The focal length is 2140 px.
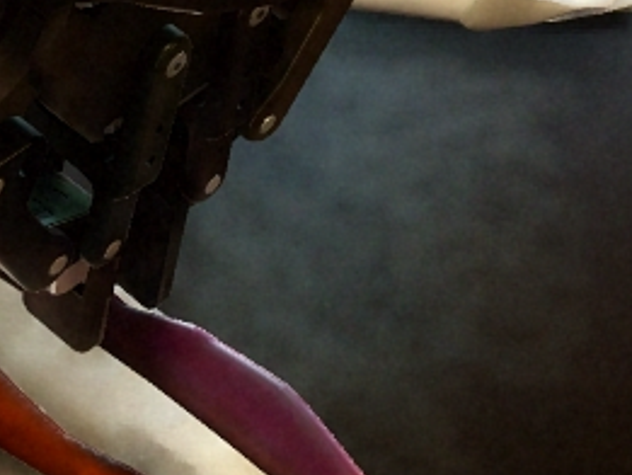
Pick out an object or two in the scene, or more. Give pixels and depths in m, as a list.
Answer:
- purple plastic knife (320, 464): 0.483 m

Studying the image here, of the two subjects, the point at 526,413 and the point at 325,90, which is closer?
the point at 526,413

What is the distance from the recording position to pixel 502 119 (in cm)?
72.8

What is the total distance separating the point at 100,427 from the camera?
1.881ft

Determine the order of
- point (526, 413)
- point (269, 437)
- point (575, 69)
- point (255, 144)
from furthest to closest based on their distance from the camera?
point (575, 69) → point (255, 144) → point (526, 413) → point (269, 437)

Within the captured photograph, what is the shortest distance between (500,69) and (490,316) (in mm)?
118

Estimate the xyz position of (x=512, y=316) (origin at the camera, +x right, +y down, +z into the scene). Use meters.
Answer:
(0.061, 0.024, 0.666)

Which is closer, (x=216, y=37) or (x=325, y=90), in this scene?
(x=216, y=37)

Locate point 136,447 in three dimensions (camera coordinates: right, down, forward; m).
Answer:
(-0.048, 0.056, 0.572)

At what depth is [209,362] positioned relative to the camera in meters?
0.503

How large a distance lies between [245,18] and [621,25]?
36.1cm

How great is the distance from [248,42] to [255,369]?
9.0cm

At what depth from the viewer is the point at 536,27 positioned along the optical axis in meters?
0.767

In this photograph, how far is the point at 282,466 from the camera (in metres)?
0.481

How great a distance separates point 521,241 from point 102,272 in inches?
9.32

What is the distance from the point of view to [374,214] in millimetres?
683

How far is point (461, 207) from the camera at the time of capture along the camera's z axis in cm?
69.4

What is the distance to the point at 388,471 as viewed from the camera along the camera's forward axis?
61.2 cm
